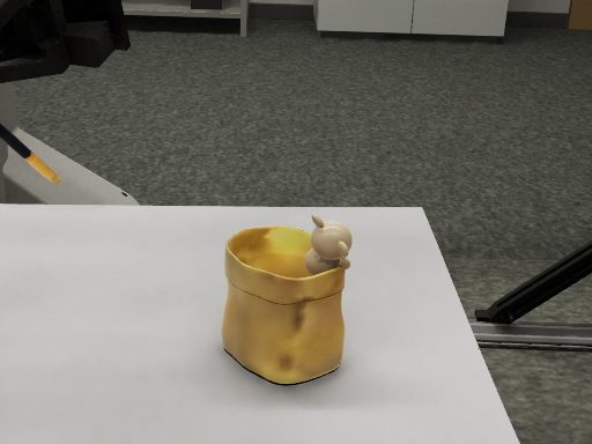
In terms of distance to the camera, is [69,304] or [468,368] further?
[69,304]

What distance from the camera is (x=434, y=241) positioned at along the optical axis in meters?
0.77

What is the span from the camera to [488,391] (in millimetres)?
565

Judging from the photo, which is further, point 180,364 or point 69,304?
point 69,304

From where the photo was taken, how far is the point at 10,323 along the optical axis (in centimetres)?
62.6

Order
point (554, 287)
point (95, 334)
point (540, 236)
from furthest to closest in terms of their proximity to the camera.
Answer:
point (540, 236), point (554, 287), point (95, 334)

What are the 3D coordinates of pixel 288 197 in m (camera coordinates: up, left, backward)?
(0.068, 0.021, -2.449)

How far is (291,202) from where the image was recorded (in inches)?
94.97

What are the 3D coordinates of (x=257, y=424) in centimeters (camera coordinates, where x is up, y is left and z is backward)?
(-12.0, 2.3, -52.7)

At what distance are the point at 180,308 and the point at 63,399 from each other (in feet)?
0.43

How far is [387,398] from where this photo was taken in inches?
21.88

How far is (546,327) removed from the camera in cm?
181.3

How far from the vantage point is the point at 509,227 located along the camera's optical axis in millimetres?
2317

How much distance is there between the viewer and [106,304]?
0.66 metres

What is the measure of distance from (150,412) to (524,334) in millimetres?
1368

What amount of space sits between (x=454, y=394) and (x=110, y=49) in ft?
0.99

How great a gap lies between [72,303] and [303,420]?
0.22m
